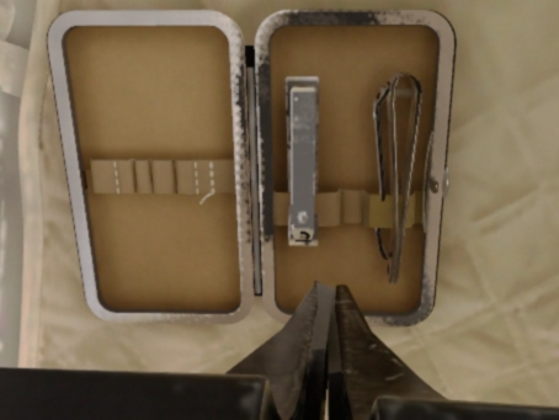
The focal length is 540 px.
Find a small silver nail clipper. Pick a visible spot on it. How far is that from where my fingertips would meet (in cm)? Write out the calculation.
Where the fingertips would meet: pixel (328, 281), depth ≈ 14.4 cm
Small silver nail clipper: pixel (298, 213), depth ≈ 17.5 cm
Ahead = object depth - fingertip depth = 17.5 - 14.4 = 3.1 cm
Right of the fingertips ≈ -0.8 cm
Down from the fingertips ≈ -1.7 cm
Total distance = √(ahead² + right² + down²) = √(3.1² + (-0.8)² + (-1.7)²) = 3.6 cm
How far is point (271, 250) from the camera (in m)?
0.18
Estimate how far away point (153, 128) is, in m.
0.18
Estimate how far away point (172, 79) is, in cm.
17.2
